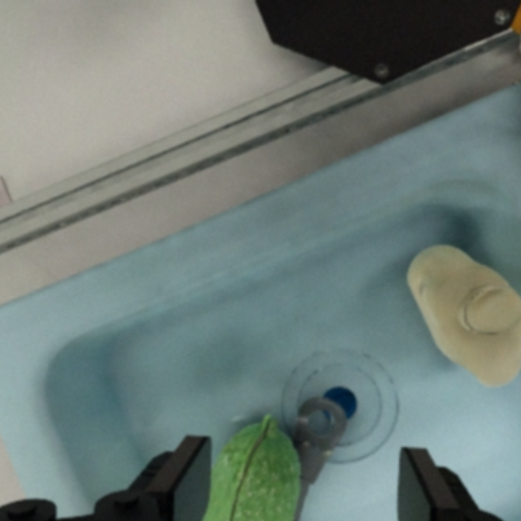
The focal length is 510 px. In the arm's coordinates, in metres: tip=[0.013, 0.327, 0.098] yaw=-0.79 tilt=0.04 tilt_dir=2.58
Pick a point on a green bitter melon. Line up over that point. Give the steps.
Green bitter melon: at (276, 475)
Spot straight below the gripper: (319, 375)
Offset right in the image ≈ -0.016 m
Offset up in the image ≈ -0.036 m
Image right, in the arm's axes = (cos(yaw), sin(yaw)) = (cos(-0.79), sin(-0.79)) = (0.704, -0.710)
Image up, in the arm's axes = (-sin(yaw), cos(yaw)) = (0.710, 0.704)
Move = offset right * image right + offset up * image up = -0.016 * (0.704, -0.710) + (-0.036) * (0.710, 0.704) = (-0.037, -0.014) m
Target = tip + move = (0.013, 0.327) + (-0.037, -0.014) = (-0.024, 0.313) m
Distance to move = sqrt((-0.037)^2 + (-0.014)^2) = 0.040 m
Lined up already (within 0.02 m)? 0.040 >= 0.02, so no
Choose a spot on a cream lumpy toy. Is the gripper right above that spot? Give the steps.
Cream lumpy toy: at (487, 304)
Spot straight below the gripper: (319, 375)
Offset right in the image ≈ 0.051 m
Offset up in the image ≈ 0.052 m
Image right, in the arm's axes = (cos(yaw), sin(yaw)) = (cos(-0.79), sin(-0.79)) = (0.704, -0.710)
Image up, in the arm's axes = (-sin(yaw), cos(yaw)) = (0.710, 0.704)
Move = offset right * image right + offset up * image up = 0.051 * (0.704, -0.710) + 0.052 * (0.710, 0.704) = (0.073, 0.000) m
Target = tip + move = (0.013, 0.327) + (0.073, 0.000) = (0.086, 0.327) m
Distance to move = sqrt(0.073^2 + 0.000^2) = 0.073 m
Lined up (within 0.02 m)? 0.073 >= 0.02, so no
